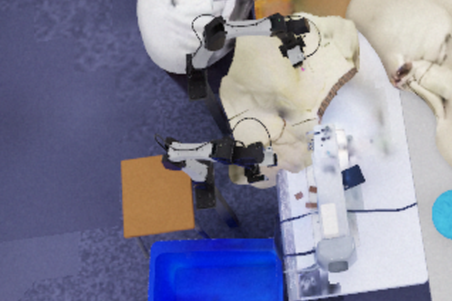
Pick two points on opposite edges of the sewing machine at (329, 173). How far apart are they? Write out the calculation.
Actual span ≈ 51.6 cm
Edges: (325, 125), (337, 261)
Apparent span = √((337 - 325)² + (261 - 125)²) = 137 px
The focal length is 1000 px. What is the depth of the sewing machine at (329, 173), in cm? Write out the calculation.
Distance from the camera = focal length × actual span / apparent span = 1000 × 51.6 / 137 = 376.6 cm
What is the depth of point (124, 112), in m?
4.909
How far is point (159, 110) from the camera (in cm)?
490.7
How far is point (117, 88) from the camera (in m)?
4.959
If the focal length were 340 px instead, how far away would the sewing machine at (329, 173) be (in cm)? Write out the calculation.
Distance from the camera = focal length × actual span / apparent span = 340 × 51.6 / 137 = 128.1 cm
